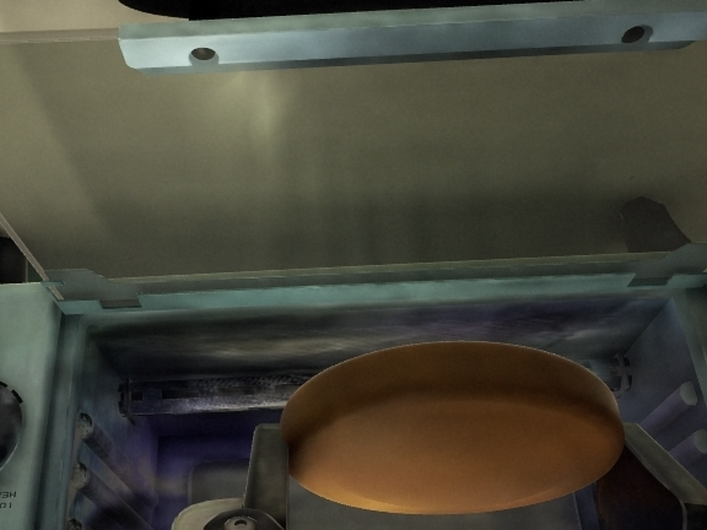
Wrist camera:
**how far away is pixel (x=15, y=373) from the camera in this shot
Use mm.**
It's 278 mm away.

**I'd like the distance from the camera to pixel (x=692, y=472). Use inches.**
Roughly 12.4 in from the viewpoint.

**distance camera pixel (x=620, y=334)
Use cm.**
Estimated at 35.7 cm.

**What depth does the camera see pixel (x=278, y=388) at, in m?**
I'd say 0.368 m.

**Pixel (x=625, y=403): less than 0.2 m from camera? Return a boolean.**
False

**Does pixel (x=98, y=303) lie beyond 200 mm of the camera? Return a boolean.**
True

